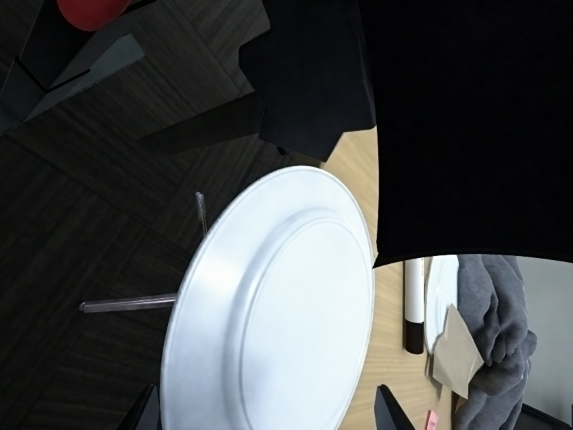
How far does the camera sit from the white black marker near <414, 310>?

Looking through the camera, the white black marker near <414, 310> is about 12 in away.

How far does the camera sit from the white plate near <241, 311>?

Looking through the camera, the white plate near <241, 311> is about 5 in away.

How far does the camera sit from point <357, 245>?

Looking through the camera, point <357, 245> is about 8 in away.

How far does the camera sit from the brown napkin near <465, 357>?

Looking through the camera, the brown napkin near <465, 357> is about 18 in away.

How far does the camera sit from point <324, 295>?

Looking through the camera, point <324, 295> is about 7 in away.

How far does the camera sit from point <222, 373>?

Looking through the camera, point <222, 373> is about 5 in away.

